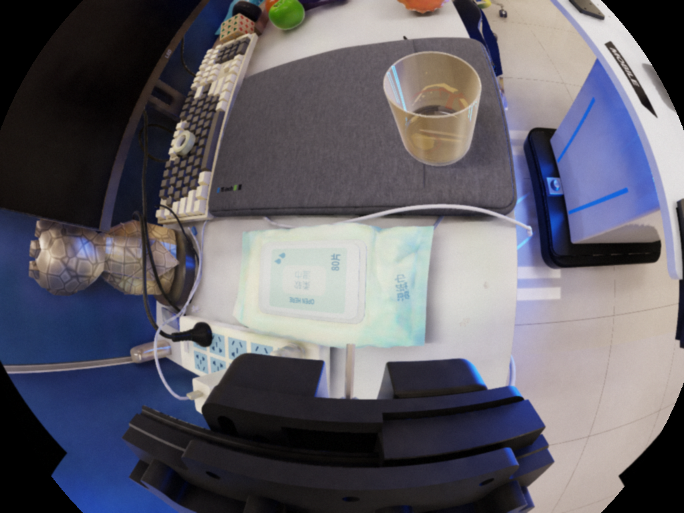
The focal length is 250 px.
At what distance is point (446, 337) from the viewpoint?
0.23m

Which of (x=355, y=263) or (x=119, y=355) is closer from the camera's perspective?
(x=355, y=263)

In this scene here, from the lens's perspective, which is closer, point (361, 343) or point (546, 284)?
point (361, 343)

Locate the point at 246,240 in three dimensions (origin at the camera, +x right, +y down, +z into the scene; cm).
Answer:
(-12.0, -2.0, 29.9)

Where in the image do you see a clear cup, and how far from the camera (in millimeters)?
(450, 100), 208 millimeters

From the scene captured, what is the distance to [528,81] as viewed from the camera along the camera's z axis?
2.670 feet

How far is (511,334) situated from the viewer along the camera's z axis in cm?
20.6

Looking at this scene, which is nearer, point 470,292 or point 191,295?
point 470,292

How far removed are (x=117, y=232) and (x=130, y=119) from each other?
6.48 inches

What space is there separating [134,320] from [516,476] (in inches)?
22.22

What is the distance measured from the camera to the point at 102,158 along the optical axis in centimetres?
19.5

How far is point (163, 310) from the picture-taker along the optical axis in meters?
0.37

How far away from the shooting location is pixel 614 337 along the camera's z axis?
1.899 feet

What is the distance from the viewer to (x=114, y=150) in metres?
0.21

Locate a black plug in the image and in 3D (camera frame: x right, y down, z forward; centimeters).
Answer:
(204, 340), at (-18.8, 11.5, 29.5)

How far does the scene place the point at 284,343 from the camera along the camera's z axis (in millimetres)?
262

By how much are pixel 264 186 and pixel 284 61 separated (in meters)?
0.29

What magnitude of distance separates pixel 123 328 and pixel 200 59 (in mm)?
663

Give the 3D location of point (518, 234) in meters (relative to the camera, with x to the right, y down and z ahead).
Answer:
(0.694, -0.088, 0.821)
